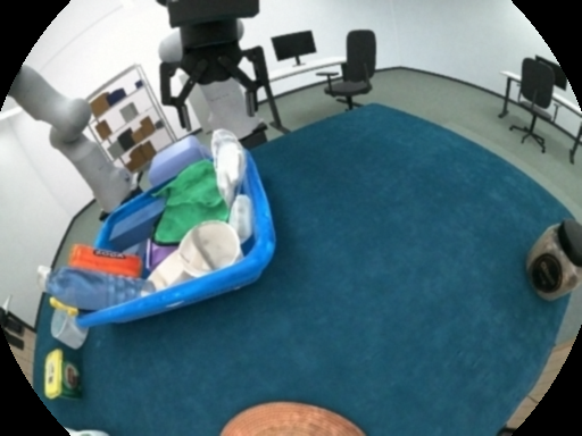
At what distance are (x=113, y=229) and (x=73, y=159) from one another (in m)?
0.370

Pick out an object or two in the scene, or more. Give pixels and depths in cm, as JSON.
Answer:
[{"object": "white packet", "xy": [230, 152], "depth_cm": 25.4}, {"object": "blue basket", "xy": [259, 251], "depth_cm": 19.6}, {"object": "blue box", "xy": [122, 242], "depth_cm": 32.7}, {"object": "white cup", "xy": [213, 246], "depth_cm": 27.0}, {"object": "glass jar", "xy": [528, 265], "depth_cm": 15.1}, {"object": "clear bottle", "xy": [90, 296], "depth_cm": 17.0}]

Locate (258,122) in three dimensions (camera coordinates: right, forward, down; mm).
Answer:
(-104, 630, -307)

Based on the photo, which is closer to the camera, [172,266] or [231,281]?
[231,281]

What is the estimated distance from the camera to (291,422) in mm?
136

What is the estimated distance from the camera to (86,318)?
0.177 meters

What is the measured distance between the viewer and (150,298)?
18.4cm

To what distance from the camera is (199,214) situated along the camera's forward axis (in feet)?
0.970

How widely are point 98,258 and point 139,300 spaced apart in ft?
0.495

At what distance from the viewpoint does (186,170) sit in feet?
1.149

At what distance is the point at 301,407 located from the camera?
14.7 cm

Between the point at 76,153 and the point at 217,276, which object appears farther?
the point at 76,153

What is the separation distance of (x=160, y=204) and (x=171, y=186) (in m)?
0.039

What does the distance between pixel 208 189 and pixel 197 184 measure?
0.087ft

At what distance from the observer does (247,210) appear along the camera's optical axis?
9.34 inches

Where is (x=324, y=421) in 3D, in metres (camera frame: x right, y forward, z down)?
(0.031, 0.131, 0.189)

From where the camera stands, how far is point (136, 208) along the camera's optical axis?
0.368 meters

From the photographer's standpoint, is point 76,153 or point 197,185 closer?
point 197,185
